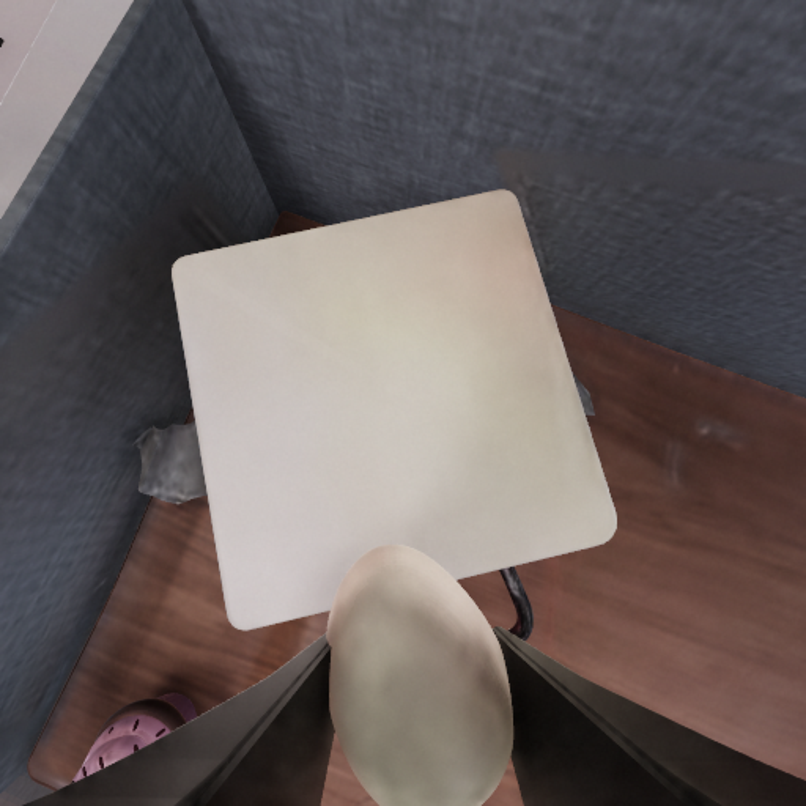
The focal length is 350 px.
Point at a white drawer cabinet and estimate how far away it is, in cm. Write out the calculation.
Location: (317, 410)
Edges: (200, 447), (566, 358)
Span in the image = √((566 - 200)² + (447 - 358)²) = 377 px
Real span ≈ 14.5 cm
Depth = focal length · real span / span in the image = 350 · 14.5 / 377 = 13.5 cm
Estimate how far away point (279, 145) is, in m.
0.209
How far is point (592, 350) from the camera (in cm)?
24.1
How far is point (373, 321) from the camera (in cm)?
13.8
